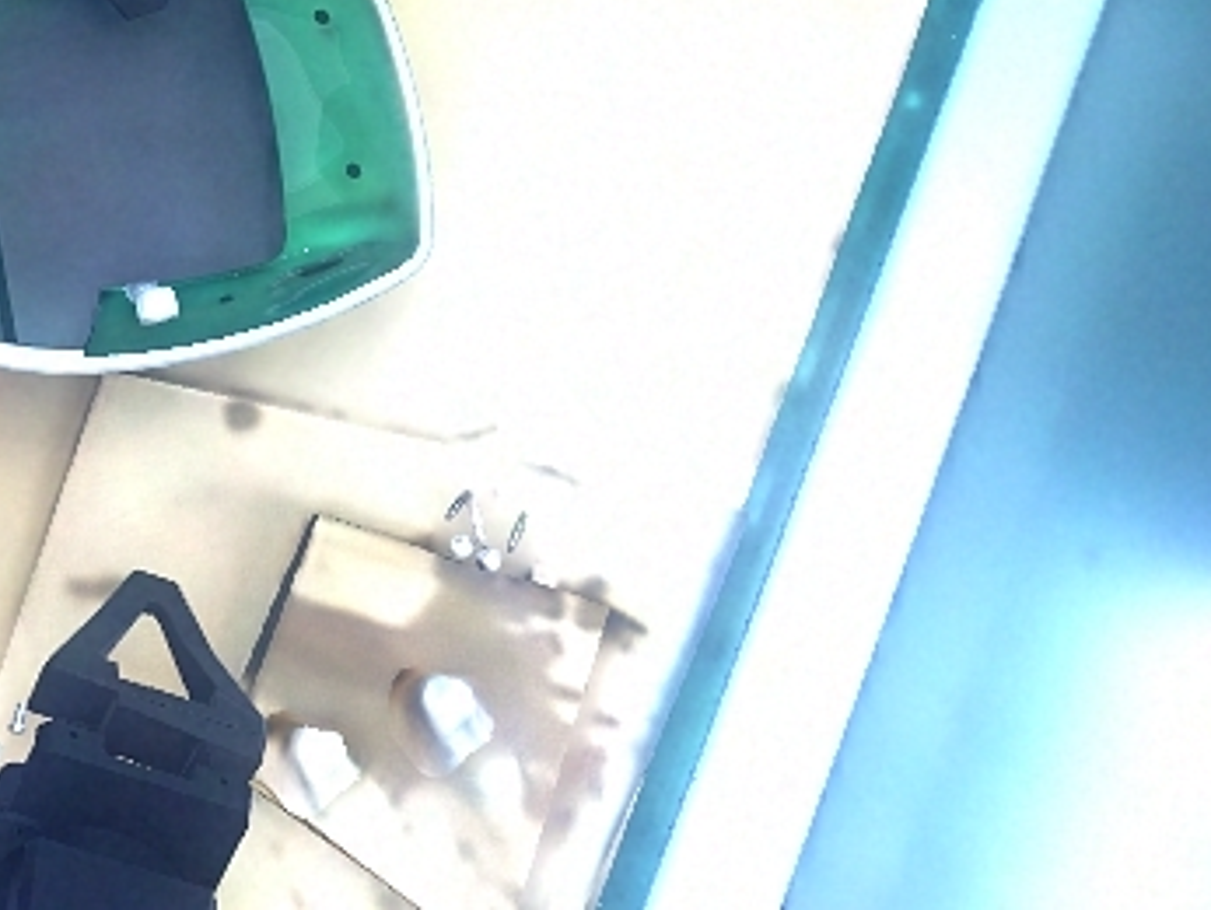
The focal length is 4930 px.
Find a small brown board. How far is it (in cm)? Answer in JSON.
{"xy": [453, 785], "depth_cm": 161.1}
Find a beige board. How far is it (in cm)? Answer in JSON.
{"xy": [169, 491], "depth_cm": 165.4}
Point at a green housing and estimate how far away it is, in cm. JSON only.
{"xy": [43, 218], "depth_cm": 158.9}
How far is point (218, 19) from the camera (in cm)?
161.4
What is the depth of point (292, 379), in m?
1.671
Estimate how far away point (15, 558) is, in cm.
165.1
